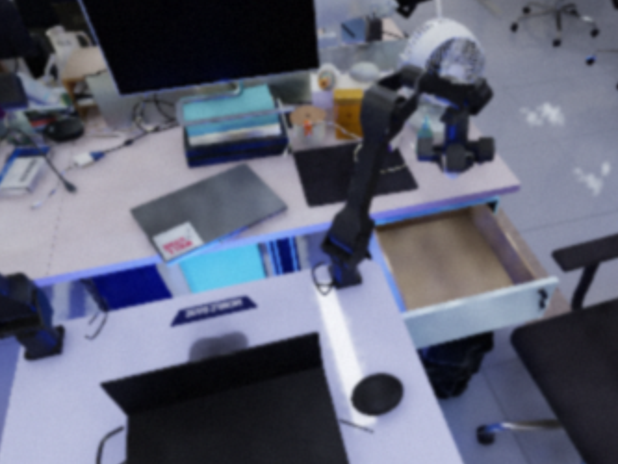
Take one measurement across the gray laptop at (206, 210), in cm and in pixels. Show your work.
True size ≈ 31.5 cm
Endpoints: (148, 238), (265, 183)
Size in the image = √((265 − 148)² + (238 − 183)²) = 129 px
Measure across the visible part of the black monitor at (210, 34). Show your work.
True size ≈ 52.5 cm
Endpoints: (98, 44), (317, 26)
Size in the image = √((317 − 98)² + (44 − 26)²) = 220 px
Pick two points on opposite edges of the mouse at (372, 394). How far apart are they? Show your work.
True size ≈ 9.2 cm
Endpoints: (350, 394), (402, 394)
Size in the image = 402 − 350 = 52 px
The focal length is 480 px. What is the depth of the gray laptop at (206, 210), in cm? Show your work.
Depth = focal length × true size / size in the image = 480 × 31.5 / 129 = 117.2 cm
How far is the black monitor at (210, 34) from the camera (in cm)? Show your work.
Depth = focal length × true size / size in the image = 480 × 52.5 / 220 = 114.5 cm
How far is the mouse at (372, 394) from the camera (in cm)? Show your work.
Depth = focal length × true size / size in the image = 480 × 9.2 / 52 = 84.9 cm
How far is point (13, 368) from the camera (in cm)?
176.2
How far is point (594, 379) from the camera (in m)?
1.23
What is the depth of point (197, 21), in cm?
114.7
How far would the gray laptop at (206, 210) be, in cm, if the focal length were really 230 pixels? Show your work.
Depth = focal length × true size / size in the image = 230 × 31.5 / 129 = 56.2 cm
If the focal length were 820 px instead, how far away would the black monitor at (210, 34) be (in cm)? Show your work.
Depth = focal length × true size / size in the image = 820 × 52.5 / 220 = 195.7 cm
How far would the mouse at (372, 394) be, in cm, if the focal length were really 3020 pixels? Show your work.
Depth = focal length × true size / size in the image = 3020 × 9.2 / 52 = 534.3 cm
